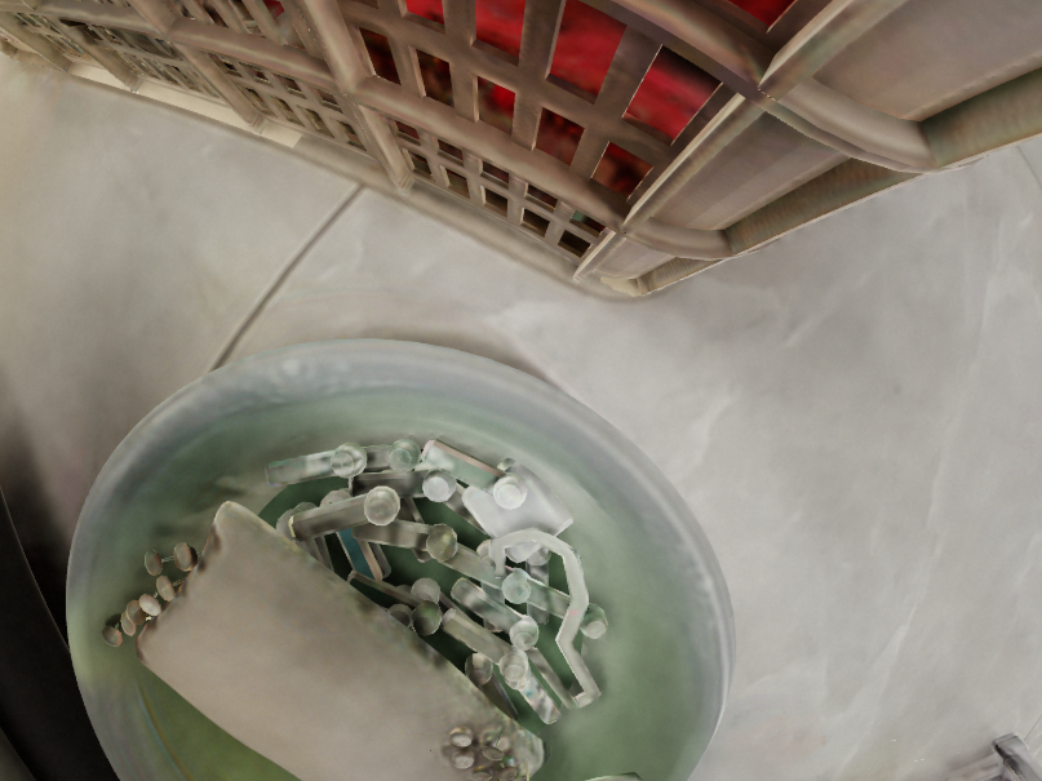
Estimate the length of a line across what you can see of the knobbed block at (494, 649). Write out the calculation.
Physical size ≈ 4.7 cm
Endpoints: (445, 612), (525, 672)
Apparent size = √((525 − 445)² + (672 − 612)²) = 100 px
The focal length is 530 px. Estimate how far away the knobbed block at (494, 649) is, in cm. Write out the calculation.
Distance from the camera = focal length × physical size / apparent size = 530 × 4.7 / 100 = 24.9 cm
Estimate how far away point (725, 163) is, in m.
0.097
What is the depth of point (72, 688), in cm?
16.7
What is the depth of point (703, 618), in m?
0.196
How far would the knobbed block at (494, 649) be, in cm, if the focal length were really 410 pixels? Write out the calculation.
Distance from the camera = focal length × physical size / apparent size = 410 × 4.7 / 100 = 19.3 cm
